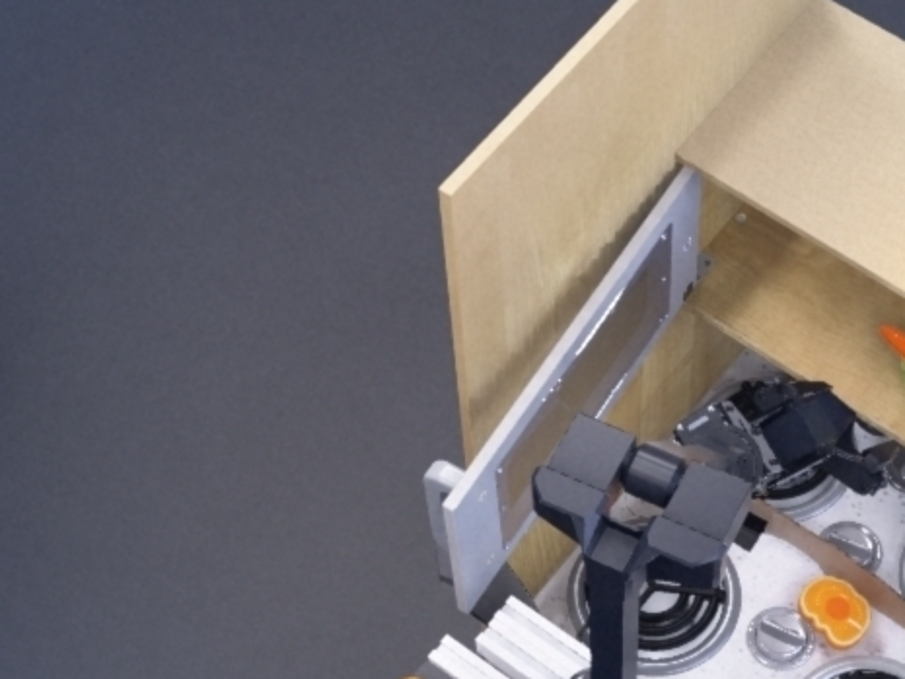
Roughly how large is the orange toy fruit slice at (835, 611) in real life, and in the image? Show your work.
Real span ~ 6.0 cm
Opposite edges: (807, 583), (861, 637)
Span in pixels = sqrt((861 - 807)**2 + (637 - 583)**2) = 76 px
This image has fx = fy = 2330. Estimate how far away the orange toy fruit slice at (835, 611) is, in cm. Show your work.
Distance = focal length * real span / span in pixels = 2330 * 6.0 / 76 = 183.9 cm
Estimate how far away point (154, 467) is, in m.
2.63
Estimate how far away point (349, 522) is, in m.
2.59
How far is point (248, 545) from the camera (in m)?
2.58
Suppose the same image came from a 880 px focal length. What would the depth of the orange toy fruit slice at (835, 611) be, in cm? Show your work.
Distance = focal length * real span / span in pixels = 880 * 6.0 / 76 = 69.5 cm
